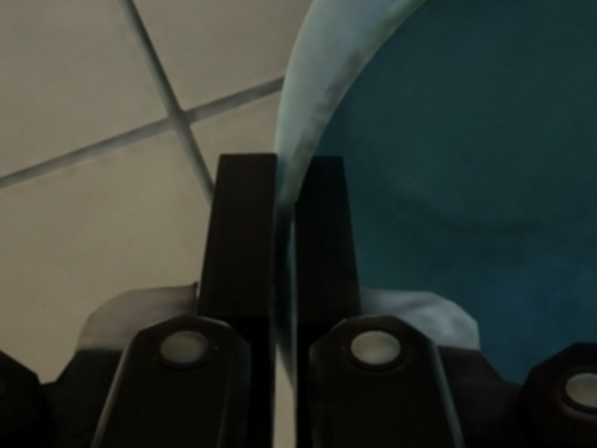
Judge whether the spot at pixel [343, 349] lies more than 42 mm away from the camera. Yes or no?
Answer: Yes
How far is the spot at pixel [561, 96] from the spot at pixel [588, 204]? Measure in mm. Number only.
Answer: 23
What's the distance to the spot at pixel [457, 310] from the camera position? Measure in mm. Number only.
Answer: 119
Which sits closer to the camera, the spot at pixel [76, 416] or the spot at pixel [458, 113], in this frame?
Answer: spot at pixel [76, 416]
Looking at this photo, what's the depth of the spot at pixel [412, 155]? Measure in mm. Number only.
Answer: 201
Work out how far the spot at pixel [561, 96] is from the camera's viewpoint. Measure in mm. Number only.
Answer: 199
Could you estimate how far the spot at pixel [588, 204] is from the camera? Measure in mm. Number only.
Answer: 211
